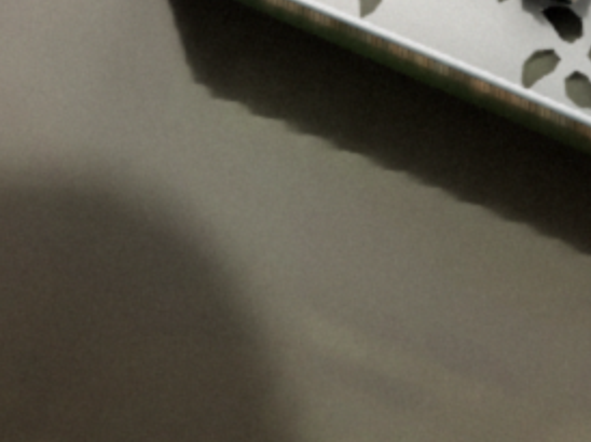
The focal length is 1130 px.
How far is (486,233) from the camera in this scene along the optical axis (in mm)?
243

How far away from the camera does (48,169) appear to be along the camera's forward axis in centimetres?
24.8

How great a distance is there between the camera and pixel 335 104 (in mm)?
243

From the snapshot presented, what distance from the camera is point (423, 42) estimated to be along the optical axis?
238 mm

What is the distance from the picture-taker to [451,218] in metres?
0.24

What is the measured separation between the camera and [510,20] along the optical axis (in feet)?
0.78

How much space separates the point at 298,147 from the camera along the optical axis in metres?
0.24

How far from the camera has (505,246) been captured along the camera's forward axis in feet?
0.80
